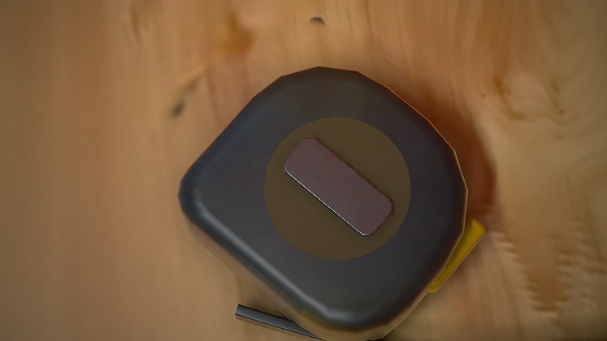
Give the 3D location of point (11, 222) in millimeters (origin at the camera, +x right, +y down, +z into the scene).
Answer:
(-81, 15, 417)

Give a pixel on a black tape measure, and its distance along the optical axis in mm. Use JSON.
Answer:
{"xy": [316, 237], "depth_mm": 384}

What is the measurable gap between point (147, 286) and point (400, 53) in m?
0.098

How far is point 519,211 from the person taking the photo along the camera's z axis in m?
0.420

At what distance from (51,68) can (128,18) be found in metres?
0.027

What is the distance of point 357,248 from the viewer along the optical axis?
38.3 centimetres

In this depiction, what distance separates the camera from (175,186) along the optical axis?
42.0cm

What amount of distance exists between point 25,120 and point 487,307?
140 millimetres

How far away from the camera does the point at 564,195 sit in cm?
42.1

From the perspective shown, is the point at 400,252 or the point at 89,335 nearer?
the point at 400,252

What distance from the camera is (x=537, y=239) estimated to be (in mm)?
418

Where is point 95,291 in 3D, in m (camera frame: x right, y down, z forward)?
(-0.057, 0.033, 0.413)

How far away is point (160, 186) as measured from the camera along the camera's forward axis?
0.420m

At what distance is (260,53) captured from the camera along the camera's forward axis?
43.1 cm

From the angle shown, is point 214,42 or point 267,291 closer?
point 267,291

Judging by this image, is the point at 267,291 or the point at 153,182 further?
the point at 153,182

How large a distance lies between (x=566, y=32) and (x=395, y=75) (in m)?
0.052

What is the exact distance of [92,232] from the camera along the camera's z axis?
41.7 cm
